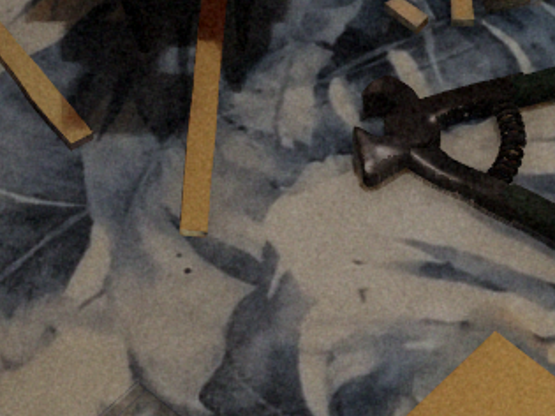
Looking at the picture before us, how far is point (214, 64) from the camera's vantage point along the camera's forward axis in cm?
51.4

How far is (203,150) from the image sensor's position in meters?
0.484

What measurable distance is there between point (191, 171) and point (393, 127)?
0.081 metres

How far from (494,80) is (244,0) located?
0.356ft

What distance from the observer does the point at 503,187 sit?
457 mm

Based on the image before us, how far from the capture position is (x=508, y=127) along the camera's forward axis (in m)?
0.477

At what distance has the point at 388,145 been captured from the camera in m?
0.468

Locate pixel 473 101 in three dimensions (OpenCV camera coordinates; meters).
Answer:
(0.079, -0.043, 0.486)

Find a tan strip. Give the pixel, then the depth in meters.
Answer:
(207,76), 0.509 meters

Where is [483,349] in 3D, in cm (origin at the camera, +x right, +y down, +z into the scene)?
(7.2, 5.0, 42.1)

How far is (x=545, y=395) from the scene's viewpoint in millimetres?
408

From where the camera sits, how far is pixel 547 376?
1.355ft

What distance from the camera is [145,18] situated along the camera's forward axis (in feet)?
1.559
